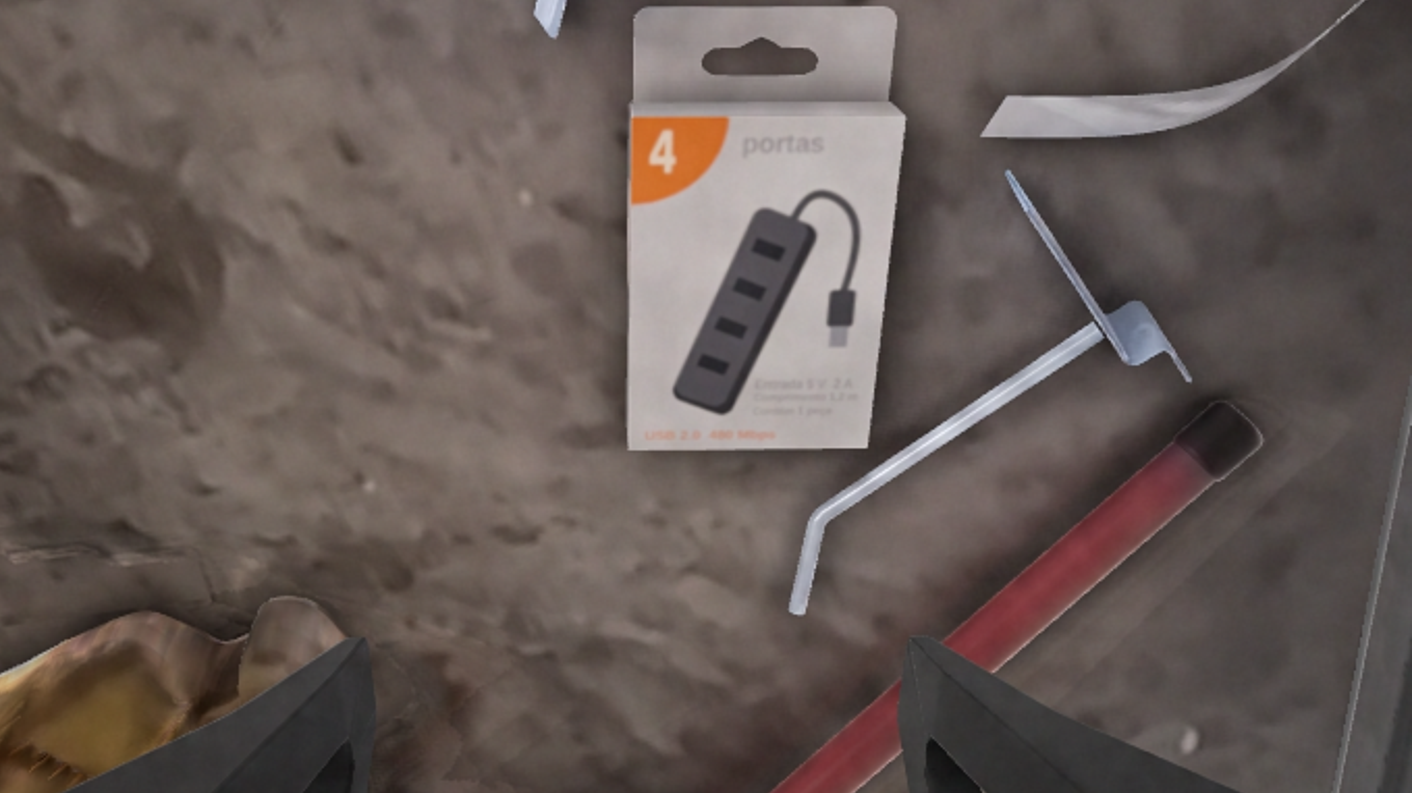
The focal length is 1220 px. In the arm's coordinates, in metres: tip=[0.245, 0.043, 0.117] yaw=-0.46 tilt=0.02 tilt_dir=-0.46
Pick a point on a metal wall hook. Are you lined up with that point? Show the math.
Metal wall hook: at (987, 407)
Where the gripper would land: (614, 297)
Error right in the picture ≈ 0.092 m
Error up in the picture ≈ -0.025 m
Picture right, in the arm's axes = (cos(yaw), sin(yaw)) = (cos(-0.46), sin(-0.46)) = (0.896, -0.444)
Picture up, in the arm's axes = (-sin(yaw), cos(yaw)) = (0.444, 0.896)
Move = error right × picture right + error up × picture up = 0.092 × (0.896, -0.444) + (-0.025) × (0.444, 0.896) = (0.071, -0.063) m
New position = tip + move = (0.245, 0.043) + (0.071, -0.063) = (0.316, -0.020) m
Distance to move = √(0.071² + (-0.063)²) = 0.095 m
Lined up (within 0.02 m)? 0.095 ≥ 0.02, so no
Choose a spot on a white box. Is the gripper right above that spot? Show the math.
White box: at (798, 343)
Where the gripper would land: (614, 297)
Error right in the picture ≈ 0.043 m
Error up in the picture ≈ -0.006 m
Picture right, in the arm's axes = (cos(yaw), sin(yaw)) = (cos(-0.46), sin(-0.46)) = (0.896, -0.444)
Picture up, in the arm's axes = (-sin(yaw), cos(yaw)) = (0.444, 0.896)
Move = error right × picture right + error up × picture up = 0.043 × (0.896, -0.444) + (-0.006) × (0.444, 0.896) = (0.036, -0.024) m
New position = tip + move = (0.245, 0.043) + (0.036, -0.024) = (0.281, 0.019) m
Distance to move = √(0.036² + (-0.024)²) = 0.043 m
Lined up (within 0.02 m)? 0.043 ≥ 0.02, so no
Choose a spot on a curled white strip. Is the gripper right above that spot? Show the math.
Curled white strip: at (1103, 117)
Where the gripper would land: (614, 297)
Error right in the picture ≈ 0.105 m
Error up in the picture ≈ 0.045 m
Picture right, in the arm's axes = (cos(yaw), sin(yaw)) = (cos(-0.46), sin(-0.46)) = (0.896, -0.444)
Picture up, in the arm's axes = (-sin(yaw), cos(yaw)) = (0.444, 0.896)
Move = error right × picture right + error up × picture up = 0.105 × (0.896, -0.444) + 0.045 × (0.444, 0.896) = (0.114, -0.006) m
New position = tip + move = (0.245, 0.043) + (0.114, -0.006) = (0.359, 0.037) m
Distance to move = √(0.114² + (-0.006)²) = 0.114 m
Lined up (within 0.02 m)? 0.114 ≥ 0.02, so no
